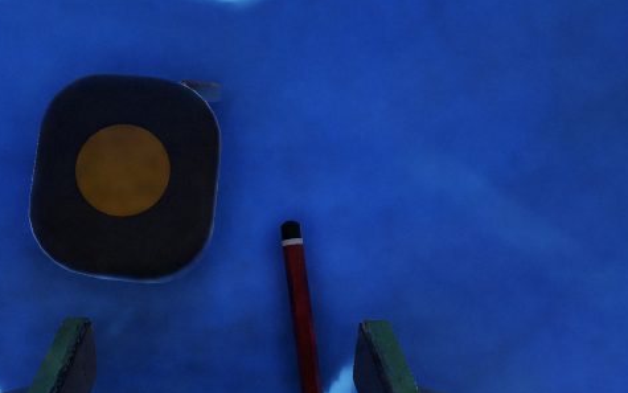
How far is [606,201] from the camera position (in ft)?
0.657

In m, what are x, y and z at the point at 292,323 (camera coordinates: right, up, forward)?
(-0.010, -0.047, 0.177)

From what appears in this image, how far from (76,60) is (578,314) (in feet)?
0.694

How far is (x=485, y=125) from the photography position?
0.667 ft

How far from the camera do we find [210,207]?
6.02 inches

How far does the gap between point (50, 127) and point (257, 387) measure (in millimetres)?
115

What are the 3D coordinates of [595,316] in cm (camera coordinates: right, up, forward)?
(9.7, -4.5, 19.5)

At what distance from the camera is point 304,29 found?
0.204m

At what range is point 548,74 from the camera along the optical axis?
8.09 inches

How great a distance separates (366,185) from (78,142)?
106 mm

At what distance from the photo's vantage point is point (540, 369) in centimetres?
19.1

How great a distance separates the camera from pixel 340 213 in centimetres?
19.2

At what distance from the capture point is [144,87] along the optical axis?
0.504 feet

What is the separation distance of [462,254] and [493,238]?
0.013 metres
